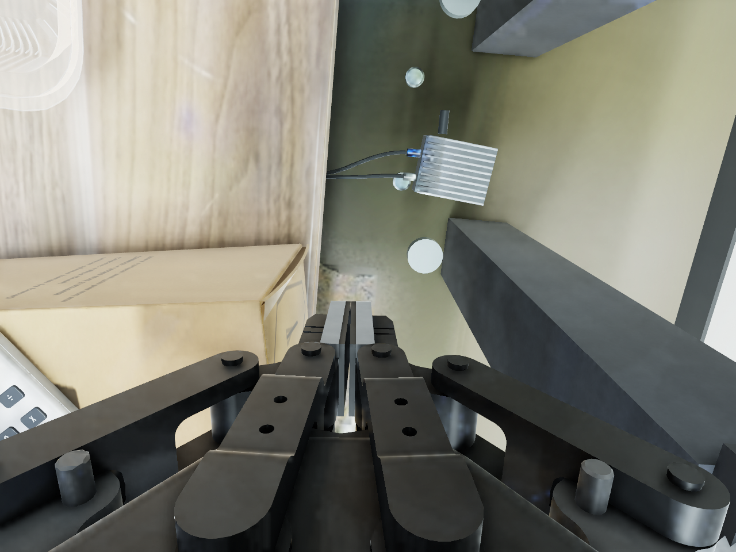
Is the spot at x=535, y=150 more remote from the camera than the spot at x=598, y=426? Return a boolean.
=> true
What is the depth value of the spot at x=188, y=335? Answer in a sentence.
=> The spot at x=188, y=335 sits 5.7 inches from the camera.
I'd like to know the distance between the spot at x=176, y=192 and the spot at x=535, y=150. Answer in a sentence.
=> The distance of the spot at x=176, y=192 from the spot at x=535, y=150 is about 38.9 inches.
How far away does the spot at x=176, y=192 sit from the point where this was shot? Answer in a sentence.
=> Relative to the camera, the spot at x=176, y=192 sits at a depth of 8.7 inches.
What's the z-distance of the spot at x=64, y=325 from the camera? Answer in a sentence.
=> Seen from the camera, the spot at x=64, y=325 lies at a depth of 5.7 inches.
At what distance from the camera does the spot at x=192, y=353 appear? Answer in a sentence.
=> The spot at x=192, y=353 appears at a camera distance of 5.8 inches.
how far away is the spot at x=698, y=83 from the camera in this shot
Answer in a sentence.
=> The spot at x=698, y=83 is at a depth of 39.8 inches.
